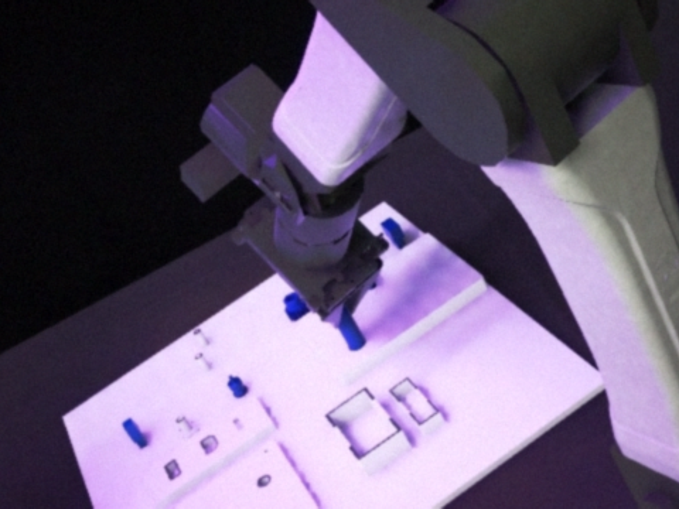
| relative depth the spot at pixel x=33, y=342 wrt the blue upright peg at x=351, y=338 | 0.300m |
| the spot at pixel x=592, y=446 distance from viewpoint | 0.735m |
| the spot at pixel x=276, y=181 depth value | 0.658m |
| farther object (the spot at pixel x=214, y=183 | the spot at pixel x=676, y=242) | the spot at pixel x=214, y=183 |
| the spot at pixel x=613, y=132 z-depth | 0.424m |
| depth reading for the spot at pixel x=610, y=95 | 0.432m |
